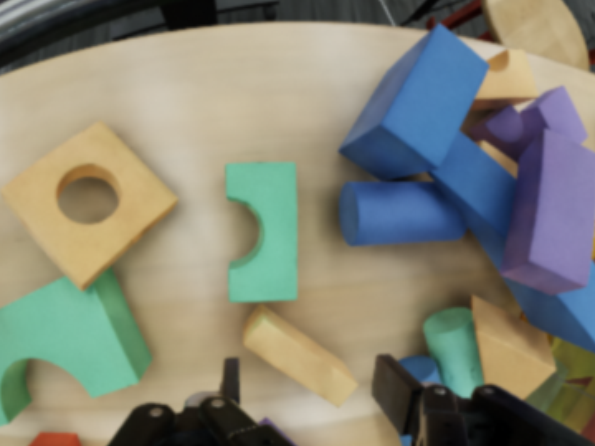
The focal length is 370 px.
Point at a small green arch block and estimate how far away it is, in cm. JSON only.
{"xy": [271, 266], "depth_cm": 19.6}
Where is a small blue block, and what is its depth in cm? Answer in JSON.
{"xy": [374, 208], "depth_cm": 19.4}
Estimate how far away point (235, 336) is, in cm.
24.0
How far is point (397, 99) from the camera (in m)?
0.150
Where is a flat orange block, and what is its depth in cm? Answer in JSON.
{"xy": [341, 384], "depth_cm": 21.1}
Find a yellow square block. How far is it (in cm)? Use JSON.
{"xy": [139, 197], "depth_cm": 19.9}
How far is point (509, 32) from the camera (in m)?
0.513
